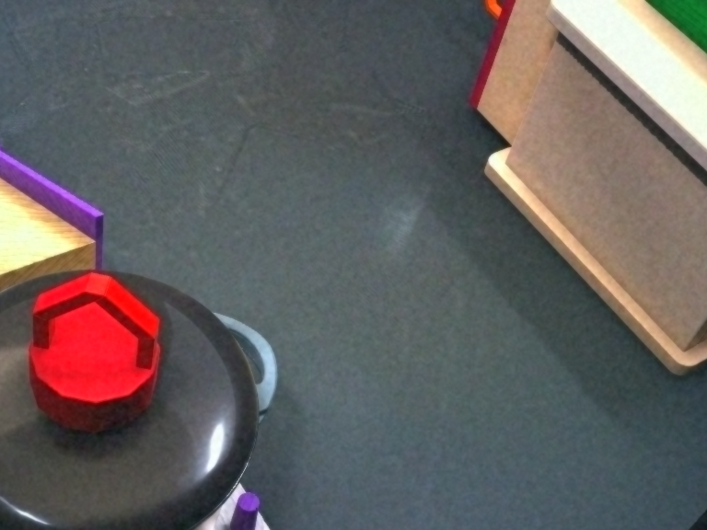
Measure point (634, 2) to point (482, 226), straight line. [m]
Roughly 0.128m.
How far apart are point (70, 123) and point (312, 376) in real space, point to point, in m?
Roughly 0.184m.
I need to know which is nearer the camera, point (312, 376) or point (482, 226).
Point (312, 376).
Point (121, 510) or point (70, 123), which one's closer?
Point (121, 510).
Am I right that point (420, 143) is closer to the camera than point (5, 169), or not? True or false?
False.
